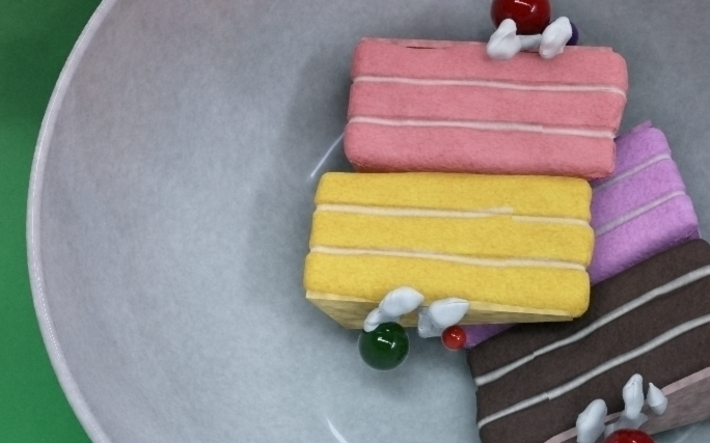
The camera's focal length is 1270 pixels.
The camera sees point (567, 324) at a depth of 0.300 m.
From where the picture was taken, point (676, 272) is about 0.290 m away.
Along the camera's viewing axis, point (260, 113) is 0.333 m out.
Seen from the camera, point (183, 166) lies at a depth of 0.316 m.
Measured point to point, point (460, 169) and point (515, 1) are 0.044 m apart.
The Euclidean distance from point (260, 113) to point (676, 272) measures 0.114 m.
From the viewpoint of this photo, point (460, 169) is 0.308 m away.
